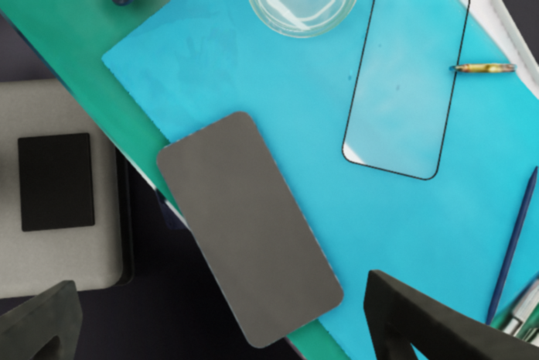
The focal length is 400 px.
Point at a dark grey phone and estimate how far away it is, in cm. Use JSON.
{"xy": [279, 262], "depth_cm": 26.9}
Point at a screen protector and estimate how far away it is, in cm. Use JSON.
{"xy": [394, 61], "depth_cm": 29.0}
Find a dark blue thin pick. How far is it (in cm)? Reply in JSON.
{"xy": [498, 295], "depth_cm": 27.7}
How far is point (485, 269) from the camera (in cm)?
28.3
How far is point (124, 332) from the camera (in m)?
1.03
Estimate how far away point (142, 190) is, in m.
1.06
